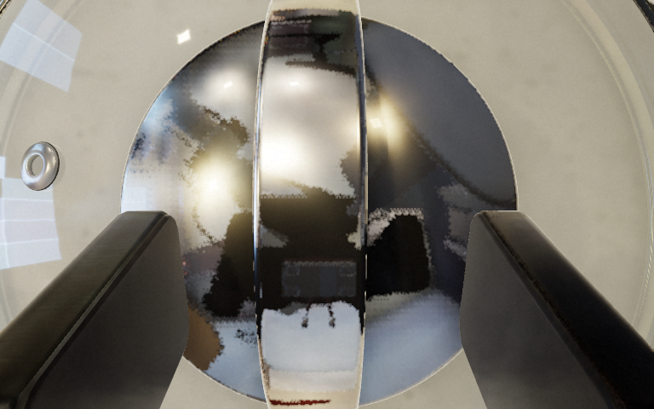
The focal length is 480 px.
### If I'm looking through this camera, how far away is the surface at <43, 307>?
4.4 cm

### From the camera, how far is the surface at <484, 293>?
6.1 cm

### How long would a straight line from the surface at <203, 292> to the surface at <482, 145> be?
5.7 cm

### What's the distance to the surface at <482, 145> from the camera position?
8.9 cm

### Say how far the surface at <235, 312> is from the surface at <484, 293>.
4.4 cm

